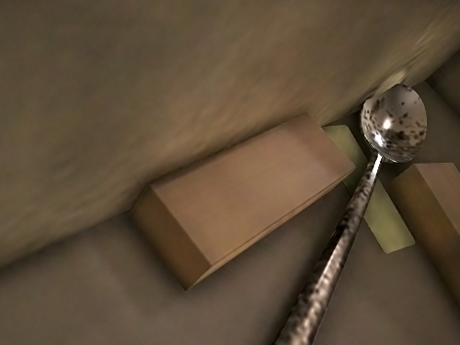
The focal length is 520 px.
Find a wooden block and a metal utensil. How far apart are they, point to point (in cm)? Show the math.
Wooden block: pixel (198, 231), depth ~ 12.7 cm
Metal utensil: pixel (402, 136), depth ~ 22.1 cm
Gap across the image ~ 9.4 cm
Depth gap = 22.1 - 12.7 = 9.4 cm
Distance = sqrt(gap across the image**2 + depth gap**2) = sqrt(9.4**2 + 9.4**2) = 13.3 cm
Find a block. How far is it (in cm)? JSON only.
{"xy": [442, 210], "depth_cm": 18.2}
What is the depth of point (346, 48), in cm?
15.7
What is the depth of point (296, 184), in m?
0.154
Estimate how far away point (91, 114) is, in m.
0.093
